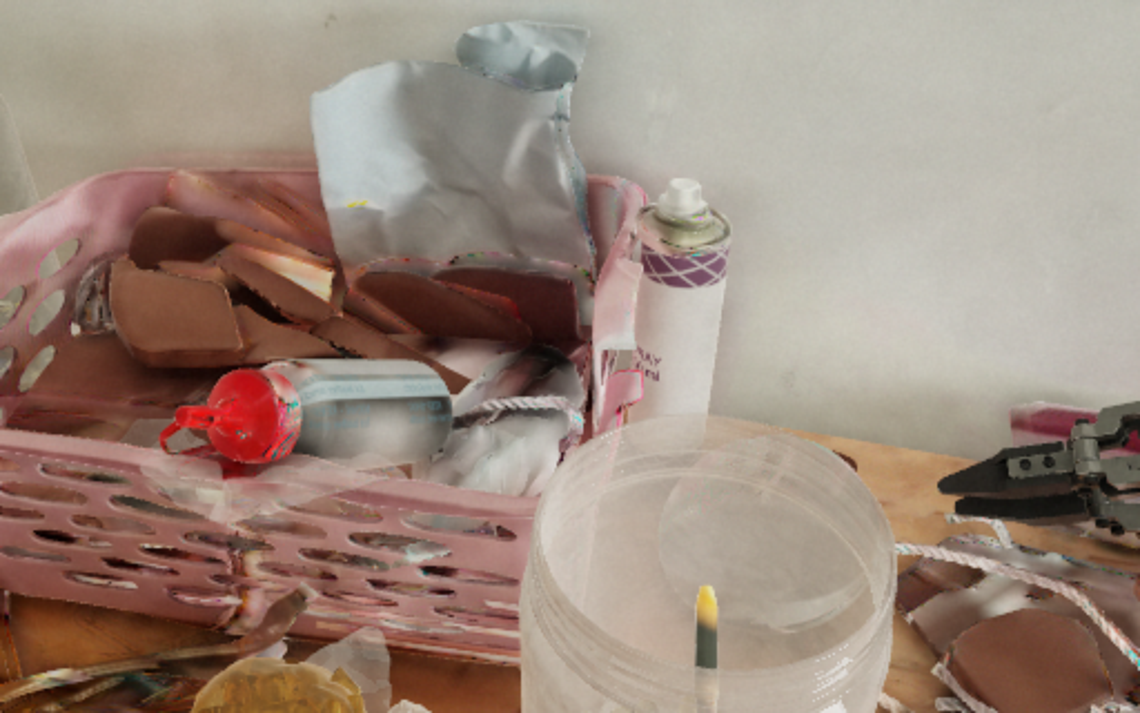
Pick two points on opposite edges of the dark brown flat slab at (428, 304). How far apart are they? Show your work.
Physical size: about 9.5 cm
Opposite edges: (343, 299), (496, 308)
Apparent size = sqrt((496 - 343)^2 + (308 - 299)^2) = 153 px
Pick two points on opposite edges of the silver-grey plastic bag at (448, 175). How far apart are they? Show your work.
Physical size: about 14.5 cm
Opposite edges: (320, 179), (585, 171)
Apparent size = sqrt((585 - 320)^2 + (179 - 171)^2) = 265 px
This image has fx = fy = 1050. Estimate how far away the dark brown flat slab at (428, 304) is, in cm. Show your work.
Depth = focal length * physical size / apparent size = 1050 * 9.5 / 153 = 65.2 cm
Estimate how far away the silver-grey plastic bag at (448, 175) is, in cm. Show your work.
Depth = focal length * physical size / apparent size = 1050 * 14.5 / 265 = 57.5 cm
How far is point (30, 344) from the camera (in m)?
0.587
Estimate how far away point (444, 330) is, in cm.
62.9
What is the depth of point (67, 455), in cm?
44.2
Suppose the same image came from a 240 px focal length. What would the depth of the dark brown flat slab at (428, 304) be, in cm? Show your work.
Depth = focal length * physical size / apparent size = 240 * 9.5 / 153 = 14.9 cm
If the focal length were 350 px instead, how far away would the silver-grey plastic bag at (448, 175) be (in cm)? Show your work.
Depth = focal length * physical size / apparent size = 350 * 14.5 / 265 = 19.2 cm
